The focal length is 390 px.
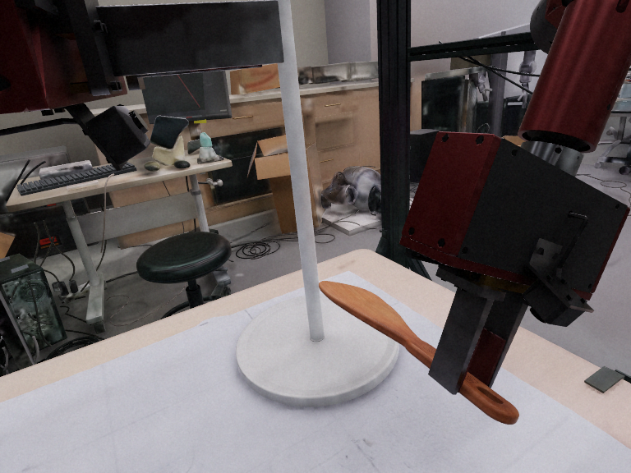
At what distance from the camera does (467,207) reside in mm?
208

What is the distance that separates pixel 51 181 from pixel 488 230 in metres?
1.870

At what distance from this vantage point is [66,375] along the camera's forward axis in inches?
20.80

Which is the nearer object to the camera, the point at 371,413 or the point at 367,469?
the point at 367,469

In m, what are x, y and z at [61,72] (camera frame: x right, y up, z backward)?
(-0.090, 0.058, -0.139)

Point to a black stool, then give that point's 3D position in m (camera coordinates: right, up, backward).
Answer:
(172,253), at (-0.480, -0.056, -1.308)

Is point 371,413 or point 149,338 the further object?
point 149,338

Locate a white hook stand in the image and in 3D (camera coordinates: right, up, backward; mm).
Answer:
[298, 354], at (-21, -144, -477)

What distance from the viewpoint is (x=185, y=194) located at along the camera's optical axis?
204.7 centimetres

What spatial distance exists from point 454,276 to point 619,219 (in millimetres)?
135

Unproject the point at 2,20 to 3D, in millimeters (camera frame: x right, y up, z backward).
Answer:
(-89, 61, -110)

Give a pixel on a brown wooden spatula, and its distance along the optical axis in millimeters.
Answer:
[383,318], 355 millimeters

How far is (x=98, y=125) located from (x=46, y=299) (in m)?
1.738

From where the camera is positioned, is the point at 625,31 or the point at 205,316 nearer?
the point at 625,31

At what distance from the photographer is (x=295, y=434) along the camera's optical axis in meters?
0.386

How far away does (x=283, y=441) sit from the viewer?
381 millimetres

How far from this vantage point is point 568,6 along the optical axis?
24.7 cm

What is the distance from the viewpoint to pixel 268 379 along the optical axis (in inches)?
17.49

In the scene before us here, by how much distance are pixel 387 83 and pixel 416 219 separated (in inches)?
47.61

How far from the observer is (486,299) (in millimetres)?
251
